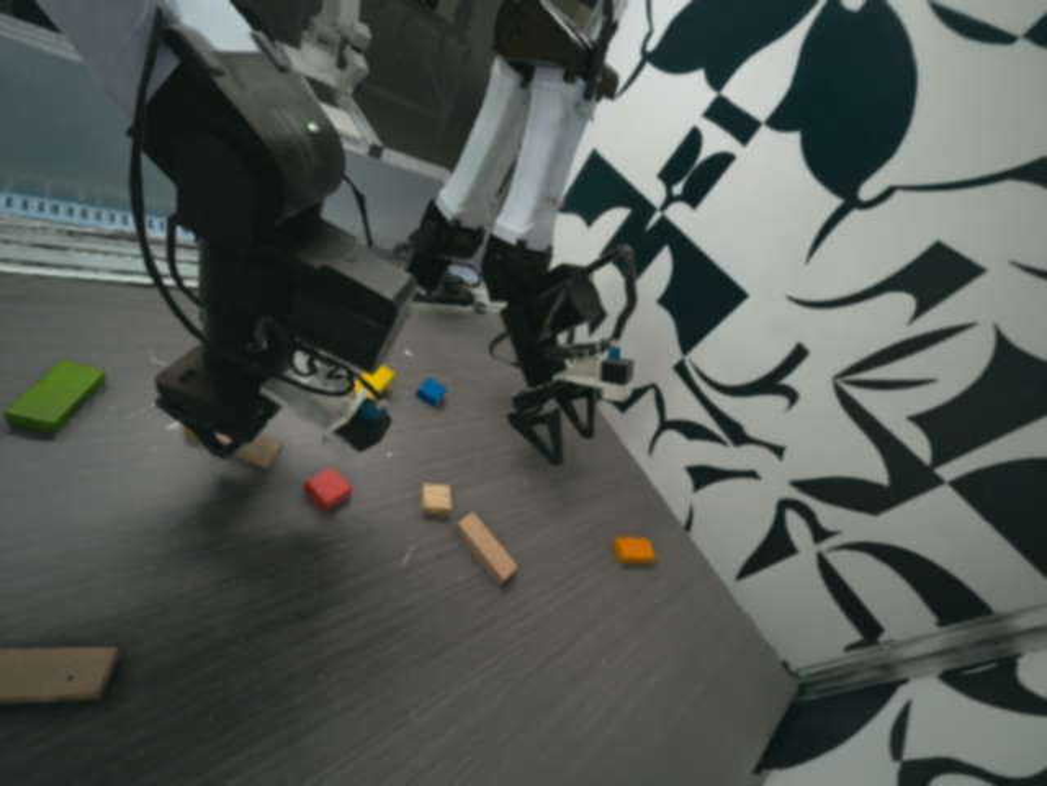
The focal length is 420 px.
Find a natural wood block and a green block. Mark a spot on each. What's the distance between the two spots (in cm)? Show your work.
Natural wood block: at (79, 665), depth: about 24.8 cm
Green block: at (31, 411), depth: about 31.6 cm
Gap across the image: about 18.4 cm
Depth gap = 31.6 - 24.8 = 6.8 cm
Straight-line distance = sqrt(gap across the image^2 + depth gap^2) = sqrt(18.4^2 + 6.8^2) = 19.6 cm
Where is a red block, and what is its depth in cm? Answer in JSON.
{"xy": [318, 487], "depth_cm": 38.8}
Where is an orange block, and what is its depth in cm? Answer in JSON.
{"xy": [629, 555], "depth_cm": 53.2}
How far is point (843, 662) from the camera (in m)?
0.54
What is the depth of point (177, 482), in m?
0.35
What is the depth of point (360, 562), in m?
0.38
